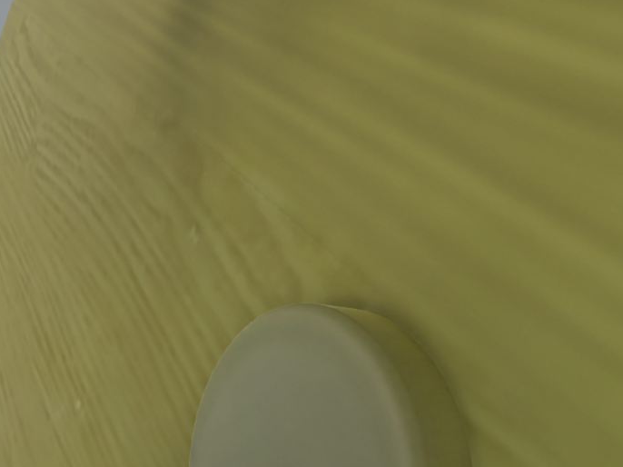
the point at (427, 390) distance from lens = 14 centimeters
camera depth of the point at (262, 395) = 17 centimeters
lens-to-point at (305, 351) distance = 16 centimeters
